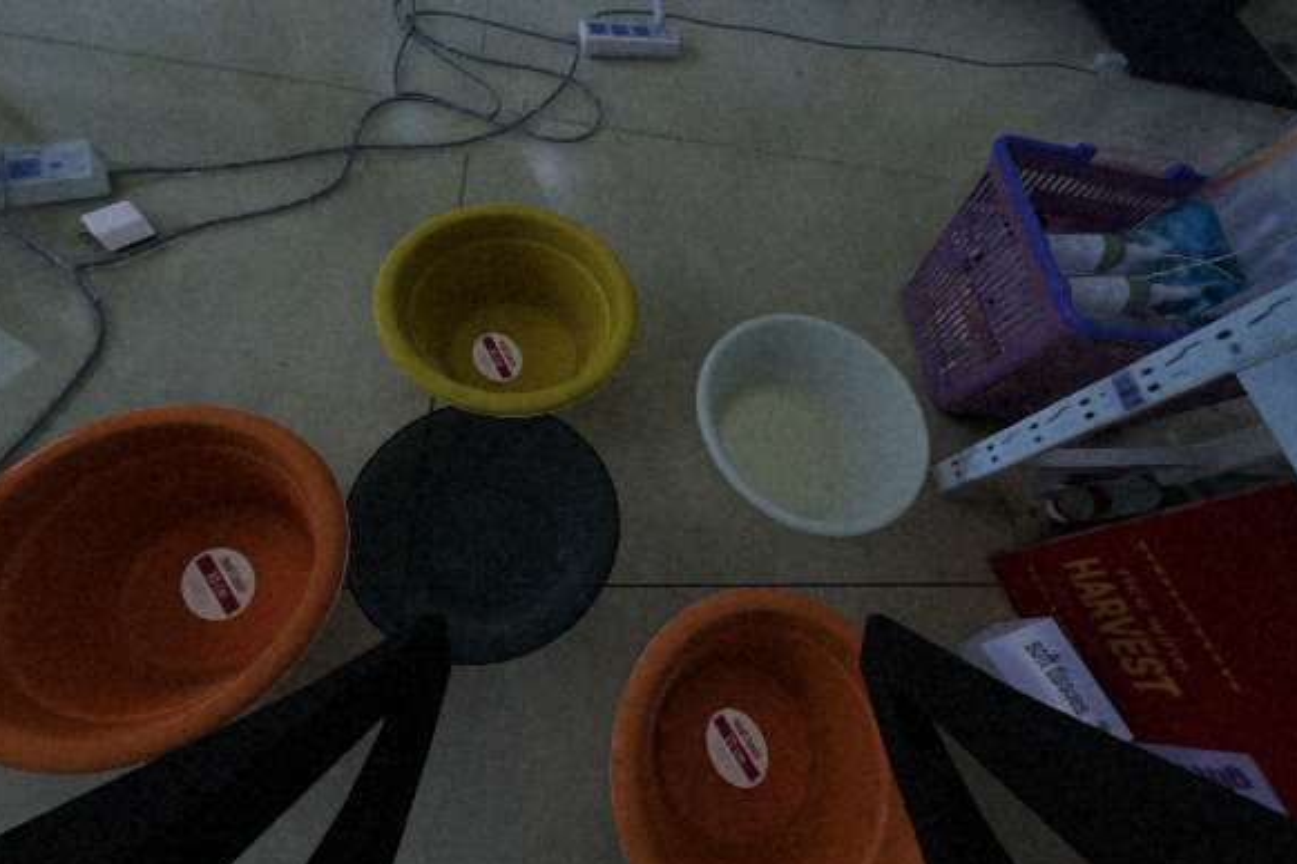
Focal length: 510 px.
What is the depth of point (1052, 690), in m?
0.576
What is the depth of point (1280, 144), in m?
0.626
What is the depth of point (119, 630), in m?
0.492
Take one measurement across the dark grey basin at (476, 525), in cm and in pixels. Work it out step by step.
Physical size ≈ 25.1 cm
Opposite edges: (350, 532), (617, 540)
Apparent size = √((617 − 350)² + (540 − 532)²) = 267 px
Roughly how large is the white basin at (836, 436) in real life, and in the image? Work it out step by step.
Physical size ≈ 29.0 cm
Opposite edges: (723, 337), (901, 515)
Apparent size = √((901 − 723)² + (515 − 337)²) = 252 px
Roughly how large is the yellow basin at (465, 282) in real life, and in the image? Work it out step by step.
Physical size ≈ 29.5 cm
Opposite edges: (373, 310), (637, 310)
Apparent size = 637 − 373 = 264 px
